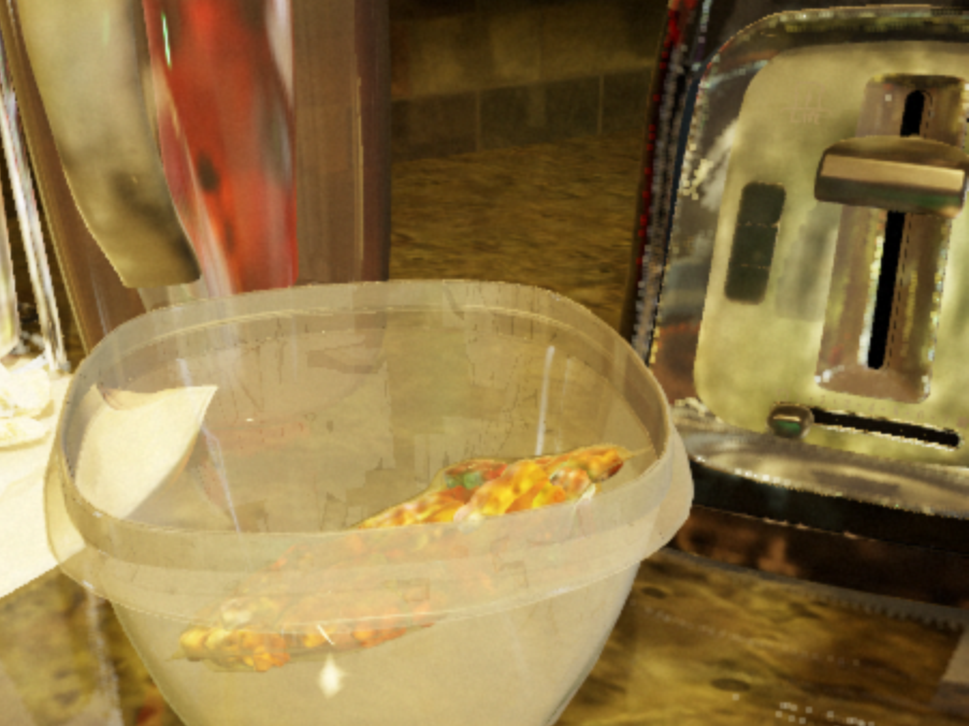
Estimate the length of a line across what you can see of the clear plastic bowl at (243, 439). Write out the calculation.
Physical size ~ 14.4 cm
Edge pixels: (52, 555), (691, 505)
Apparent size = sqrt((691 - 52)**2 + (555 - 505)**2) = 641 px
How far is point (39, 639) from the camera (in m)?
0.39
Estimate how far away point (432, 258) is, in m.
0.70
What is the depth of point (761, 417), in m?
0.39
